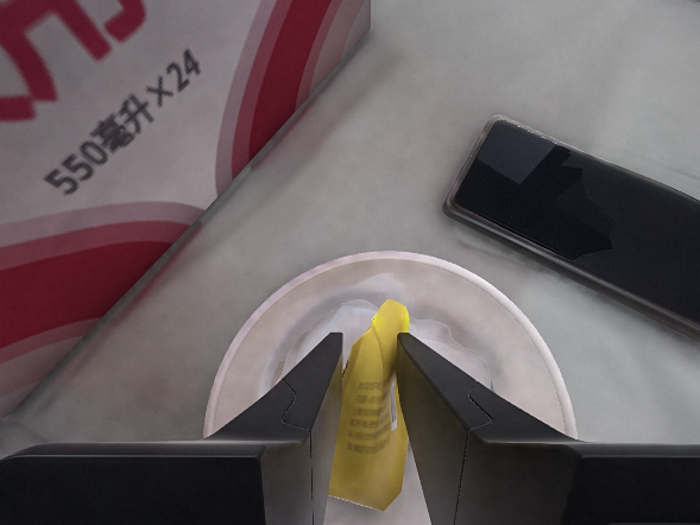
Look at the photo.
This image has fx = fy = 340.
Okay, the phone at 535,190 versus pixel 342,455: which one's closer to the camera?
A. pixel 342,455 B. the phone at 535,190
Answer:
A
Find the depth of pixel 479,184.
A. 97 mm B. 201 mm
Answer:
B
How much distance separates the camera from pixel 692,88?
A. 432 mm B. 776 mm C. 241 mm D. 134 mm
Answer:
C
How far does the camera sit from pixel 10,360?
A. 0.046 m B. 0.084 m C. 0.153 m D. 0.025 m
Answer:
C
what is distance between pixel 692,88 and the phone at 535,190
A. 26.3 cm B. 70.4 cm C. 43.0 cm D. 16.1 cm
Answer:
D
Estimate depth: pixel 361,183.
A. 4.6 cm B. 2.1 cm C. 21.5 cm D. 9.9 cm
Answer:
C
